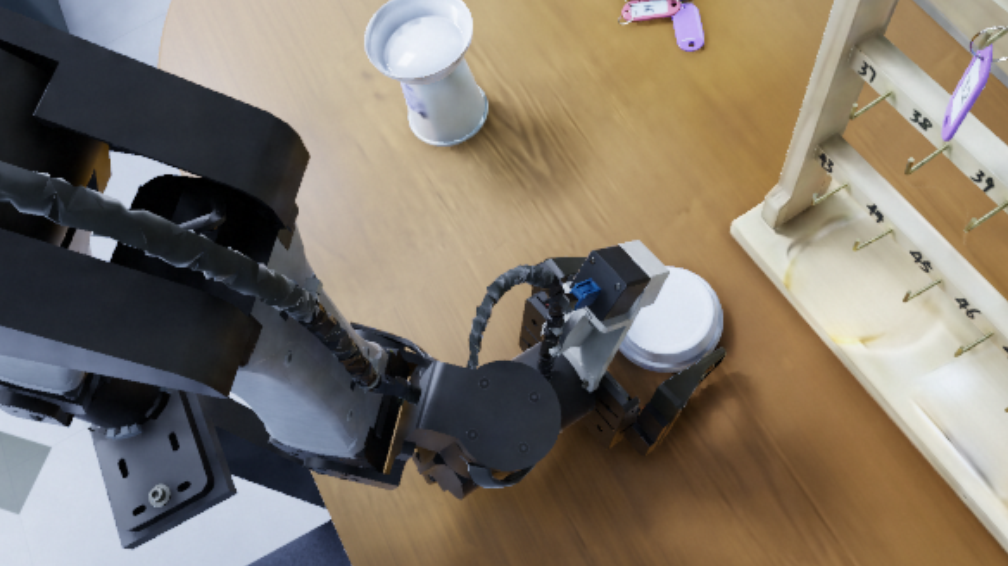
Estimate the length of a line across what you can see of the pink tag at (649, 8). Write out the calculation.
Real size: about 5.1 cm
Opposite edges: (621, 13), (681, 4)
Apparent size = sqrt((681 - 621)^2 + (13 - 4)^2) = 61 px
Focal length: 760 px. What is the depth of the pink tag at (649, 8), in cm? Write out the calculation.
Distance = focal length * real size / apparent size = 760 * 5.1 / 61 = 63.5 cm
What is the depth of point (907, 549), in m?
0.482
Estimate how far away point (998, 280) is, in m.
0.534
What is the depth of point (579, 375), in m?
0.478
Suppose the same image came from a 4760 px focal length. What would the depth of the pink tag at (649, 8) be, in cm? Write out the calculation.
Distance = focal length * real size / apparent size = 4760 * 5.1 / 61 = 398.0 cm
